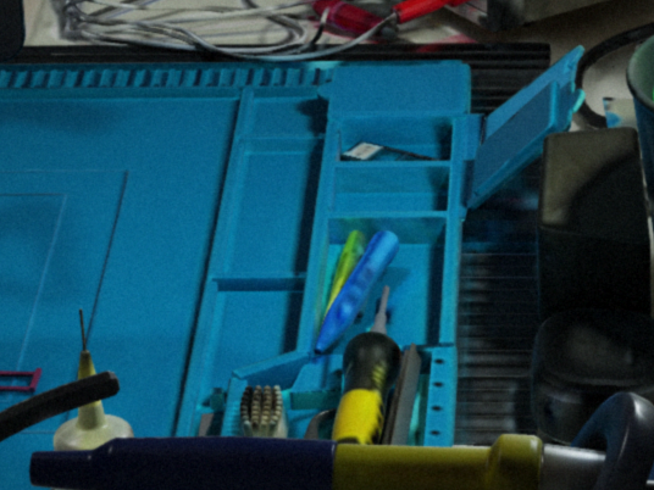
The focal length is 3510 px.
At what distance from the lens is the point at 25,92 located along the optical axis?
1.387 meters

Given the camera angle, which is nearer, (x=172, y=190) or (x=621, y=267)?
(x=621, y=267)

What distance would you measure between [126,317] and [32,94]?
193 mm

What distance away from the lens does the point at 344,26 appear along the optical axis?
1.439m

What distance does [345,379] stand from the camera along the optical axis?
1144mm

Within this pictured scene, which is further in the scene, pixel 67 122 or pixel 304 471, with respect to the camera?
pixel 67 122

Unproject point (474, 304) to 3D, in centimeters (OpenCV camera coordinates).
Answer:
(5.1, 2.1, 122.5)

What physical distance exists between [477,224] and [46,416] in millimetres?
505

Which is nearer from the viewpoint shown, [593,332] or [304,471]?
[304,471]

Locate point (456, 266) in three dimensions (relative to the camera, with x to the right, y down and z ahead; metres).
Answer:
(0.045, 0.007, 1.223)

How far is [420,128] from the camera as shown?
52.56 inches

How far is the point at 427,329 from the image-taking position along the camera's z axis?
1.205 metres

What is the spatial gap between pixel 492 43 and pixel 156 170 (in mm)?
174

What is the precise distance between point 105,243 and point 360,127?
0.121 metres

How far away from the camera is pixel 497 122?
131.6cm

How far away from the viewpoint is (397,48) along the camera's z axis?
1.427 m

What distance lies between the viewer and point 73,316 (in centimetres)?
122.3
